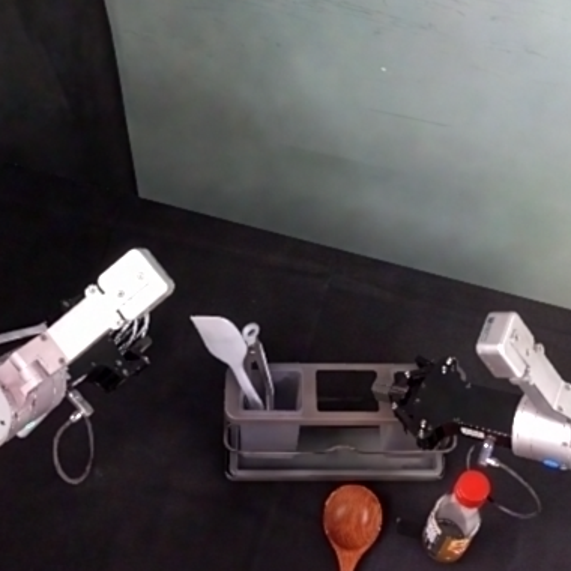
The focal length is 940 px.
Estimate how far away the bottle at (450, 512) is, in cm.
88.4
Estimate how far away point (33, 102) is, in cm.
147.3
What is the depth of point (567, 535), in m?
1.011
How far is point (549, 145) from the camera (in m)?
1.379
